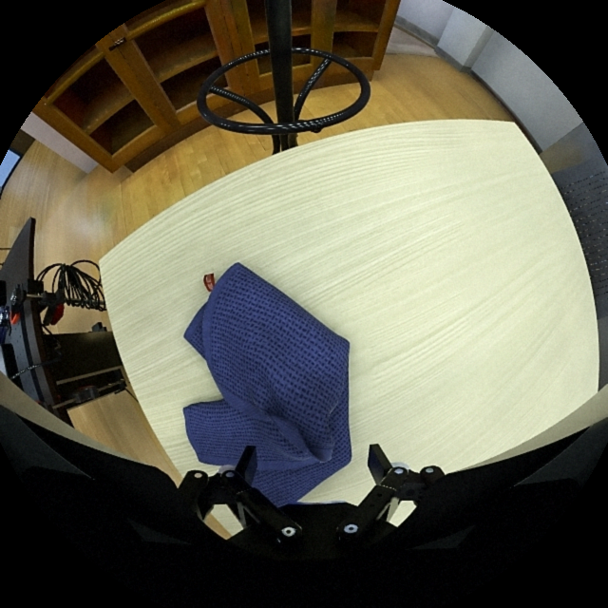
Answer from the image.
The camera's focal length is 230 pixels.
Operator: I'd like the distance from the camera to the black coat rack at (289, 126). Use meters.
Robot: 0.265 m.
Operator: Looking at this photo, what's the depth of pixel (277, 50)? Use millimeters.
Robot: 203 mm.
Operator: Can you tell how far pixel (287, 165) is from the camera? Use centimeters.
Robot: 24.3 cm.
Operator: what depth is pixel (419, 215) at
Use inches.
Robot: 9.4 in.
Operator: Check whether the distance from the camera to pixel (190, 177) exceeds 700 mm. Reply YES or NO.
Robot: YES.
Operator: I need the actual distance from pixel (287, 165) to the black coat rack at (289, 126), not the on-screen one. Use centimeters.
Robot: 9.4 cm.
